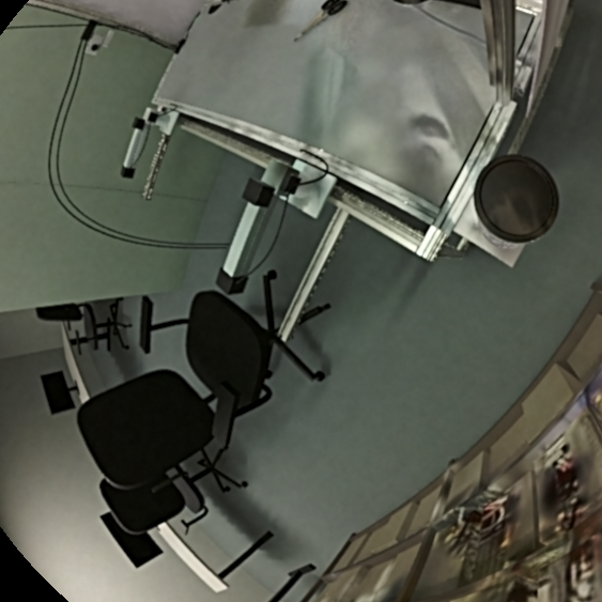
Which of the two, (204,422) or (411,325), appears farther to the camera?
(411,325)

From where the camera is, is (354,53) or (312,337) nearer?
(354,53)

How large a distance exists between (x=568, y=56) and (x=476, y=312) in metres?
1.296

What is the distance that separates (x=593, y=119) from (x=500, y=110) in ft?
3.283

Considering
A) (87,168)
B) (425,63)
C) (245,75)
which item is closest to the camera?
(425,63)

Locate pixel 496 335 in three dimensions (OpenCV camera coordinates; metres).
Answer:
(0.772, 0.151, 0.971)

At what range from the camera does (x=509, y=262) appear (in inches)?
12.92

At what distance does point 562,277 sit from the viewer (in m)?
0.780

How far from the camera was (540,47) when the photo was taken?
0.151 meters

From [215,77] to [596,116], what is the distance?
1.444 meters

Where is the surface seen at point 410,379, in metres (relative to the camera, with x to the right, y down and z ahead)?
(0.482, 0.360, 1.217)

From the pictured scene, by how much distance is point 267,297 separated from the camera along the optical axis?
4.917 ft

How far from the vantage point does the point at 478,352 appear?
102.4cm

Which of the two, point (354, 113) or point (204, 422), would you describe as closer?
point (354, 113)

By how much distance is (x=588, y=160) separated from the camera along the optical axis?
624 millimetres

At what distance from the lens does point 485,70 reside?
285 millimetres

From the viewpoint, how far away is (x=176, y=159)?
1502mm

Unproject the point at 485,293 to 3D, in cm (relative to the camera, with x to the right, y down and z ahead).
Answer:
(72.2, -2.1, 98.0)

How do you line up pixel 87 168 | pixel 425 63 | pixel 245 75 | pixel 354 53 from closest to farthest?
pixel 425 63 → pixel 354 53 → pixel 245 75 → pixel 87 168

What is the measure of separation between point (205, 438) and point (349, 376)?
2.433 feet

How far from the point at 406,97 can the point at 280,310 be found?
1314 mm

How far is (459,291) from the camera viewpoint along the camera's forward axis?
104.4cm

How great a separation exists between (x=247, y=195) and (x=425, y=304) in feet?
3.105
